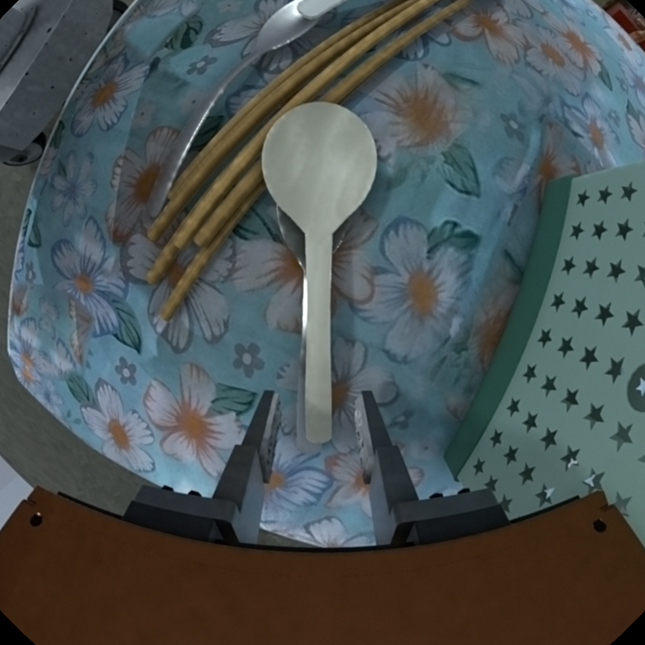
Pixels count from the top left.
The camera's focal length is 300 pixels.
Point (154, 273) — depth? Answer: 0.145 meters.
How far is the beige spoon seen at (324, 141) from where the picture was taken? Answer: 0.122 meters.
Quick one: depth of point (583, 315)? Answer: 0.098 meters.
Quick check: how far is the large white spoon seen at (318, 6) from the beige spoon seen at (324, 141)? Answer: 0.091 meters.
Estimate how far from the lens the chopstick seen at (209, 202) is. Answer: 0.131 meters.
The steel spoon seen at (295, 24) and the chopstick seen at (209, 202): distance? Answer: 0.127 meters.
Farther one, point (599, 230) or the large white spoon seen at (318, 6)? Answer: Point (599, 230).
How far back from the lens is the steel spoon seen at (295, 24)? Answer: 0.117 meters.
